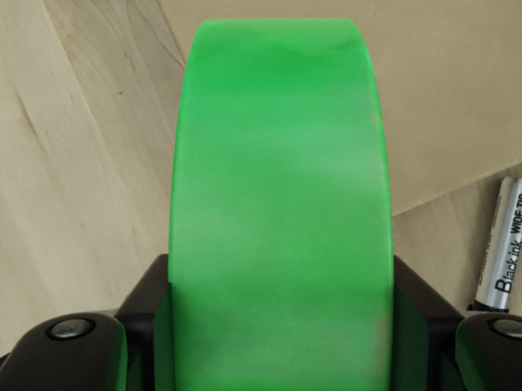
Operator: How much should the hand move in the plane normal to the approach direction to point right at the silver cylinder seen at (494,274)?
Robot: To line the gripper up with the silver cylinder seen at (494,274) in its own frame, it should move 0.156 meters to the right and 0.057 meters down.
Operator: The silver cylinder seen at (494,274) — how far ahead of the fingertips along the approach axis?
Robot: Looks like 0.182 meters.
